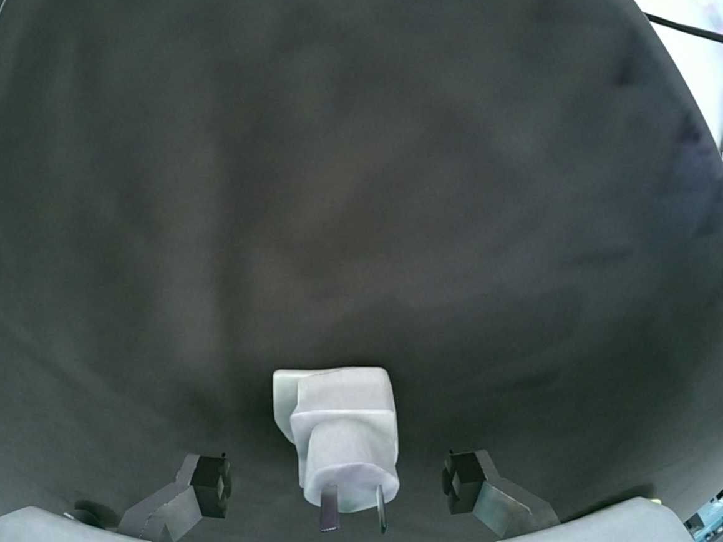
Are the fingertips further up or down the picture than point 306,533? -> In the picture, the fingertips appear further up.
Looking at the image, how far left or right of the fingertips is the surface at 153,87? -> Probably 0.057 m left.
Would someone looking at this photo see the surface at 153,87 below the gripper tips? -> No.
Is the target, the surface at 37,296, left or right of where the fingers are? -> The answer is left.
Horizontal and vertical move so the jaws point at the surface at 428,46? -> Translate 0.026 m right and 0.142 m up.
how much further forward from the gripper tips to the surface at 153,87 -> Something like 0.012 m.
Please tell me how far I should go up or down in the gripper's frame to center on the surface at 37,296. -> It's 0.056 m up.
